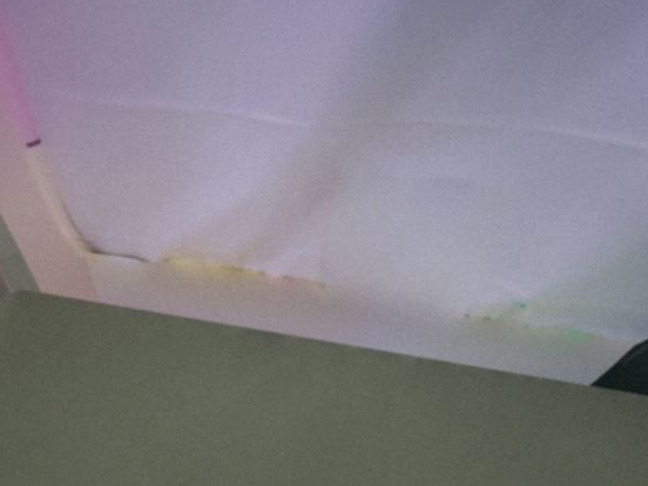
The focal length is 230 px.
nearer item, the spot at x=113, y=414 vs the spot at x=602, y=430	the spot at x=113, y=414
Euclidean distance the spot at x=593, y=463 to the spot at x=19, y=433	491 mm
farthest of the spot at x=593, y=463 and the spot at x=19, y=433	the spot at x=593, y=463
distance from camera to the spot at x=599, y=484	216 mm
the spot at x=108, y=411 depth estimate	199 mm
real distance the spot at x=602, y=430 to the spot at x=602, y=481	64 mm
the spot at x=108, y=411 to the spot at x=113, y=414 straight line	6 mm
